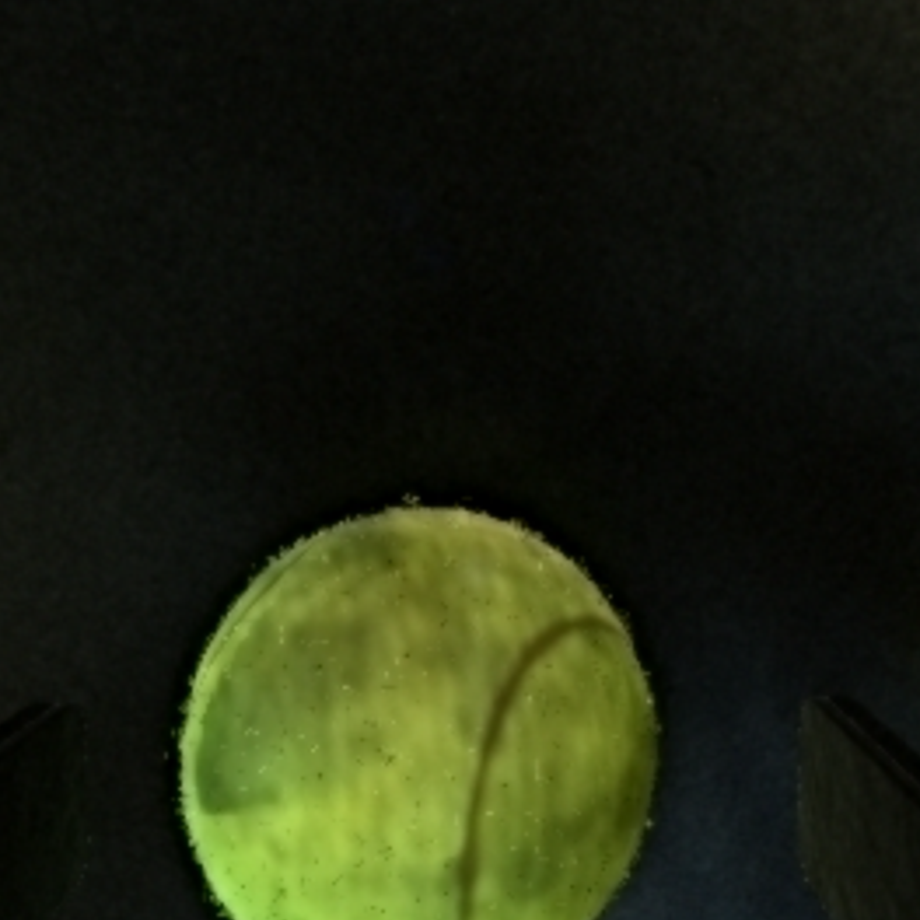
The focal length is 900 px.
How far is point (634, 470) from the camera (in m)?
0.16
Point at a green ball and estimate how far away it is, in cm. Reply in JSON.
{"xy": [484, 802], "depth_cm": 10.3}
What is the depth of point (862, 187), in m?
0.15
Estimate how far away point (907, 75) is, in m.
0.14
